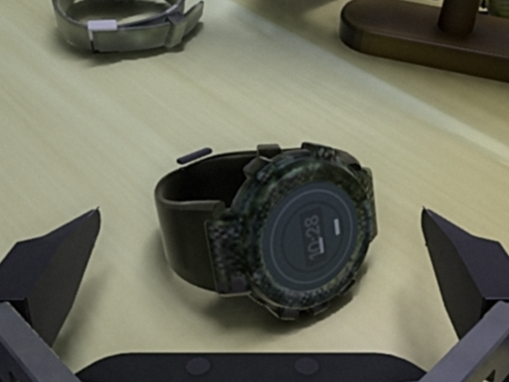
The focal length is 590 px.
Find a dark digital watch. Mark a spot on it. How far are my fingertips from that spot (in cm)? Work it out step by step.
Where the fingertips would meet: at (259, 195), depth ≈ 20.1 cm
Dark digital watch: at (306, 203), depth ≈ 17.7 cm
Forward = object depth - fingertip depth = 17.7 - 20.1 = -2.4 cm
Right of the fingertips ≈ 1.4 cm
Down from the fingertips ≈ 0.0 cm
Straight-line distance = √(forward² + right² + down²) = √((-2.4)² + 1.4² + 0.0²) = 2.8 cm
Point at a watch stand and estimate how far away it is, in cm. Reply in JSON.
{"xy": [376, 33], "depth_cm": 31.2}
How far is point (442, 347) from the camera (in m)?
0.185
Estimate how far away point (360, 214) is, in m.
0.188
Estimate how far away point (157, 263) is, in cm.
20.6
